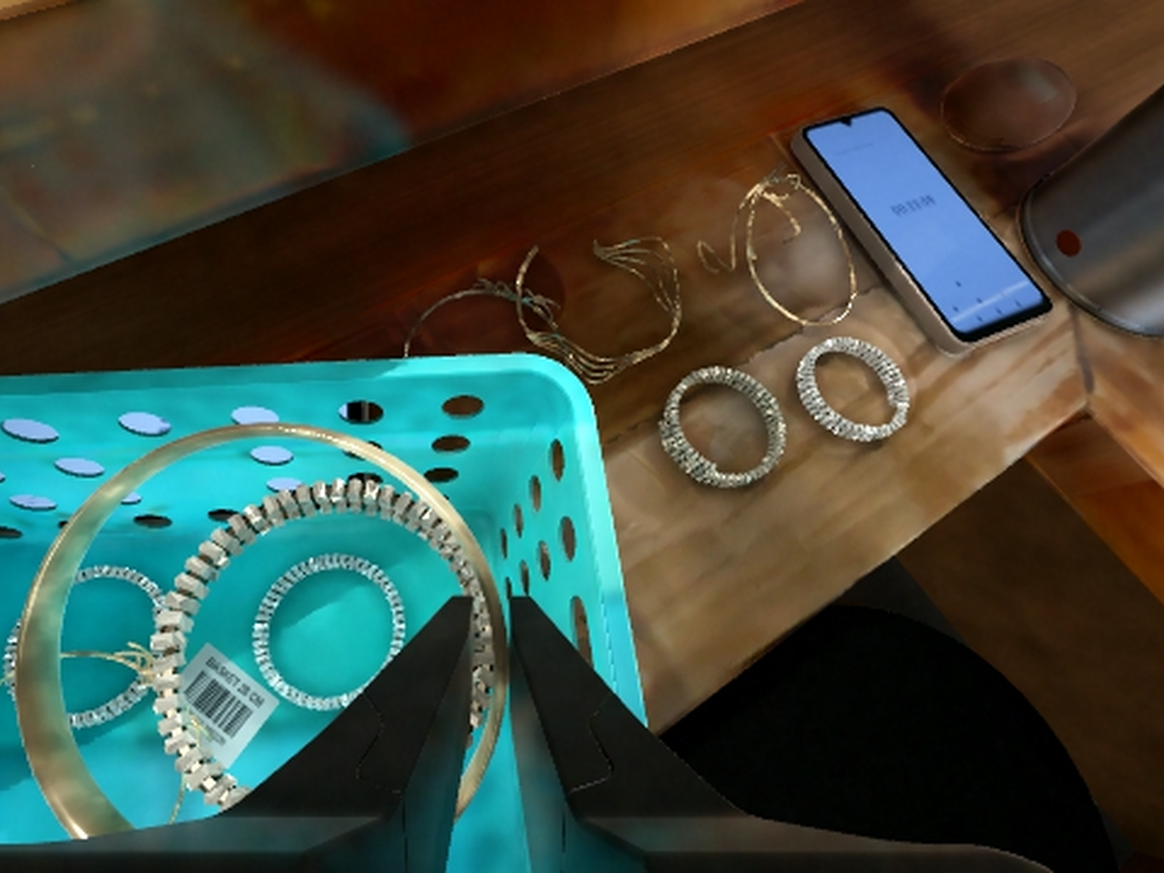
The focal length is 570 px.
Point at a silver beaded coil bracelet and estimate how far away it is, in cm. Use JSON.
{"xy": [672, 432], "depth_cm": 29.9}
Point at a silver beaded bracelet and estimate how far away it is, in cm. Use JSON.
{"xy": [813, 401], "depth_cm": 31.5}
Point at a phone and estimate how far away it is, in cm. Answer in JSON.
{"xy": [910, 248], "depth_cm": 36.1}
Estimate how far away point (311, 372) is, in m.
0.18
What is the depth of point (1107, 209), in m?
0.34
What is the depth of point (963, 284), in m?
0.35
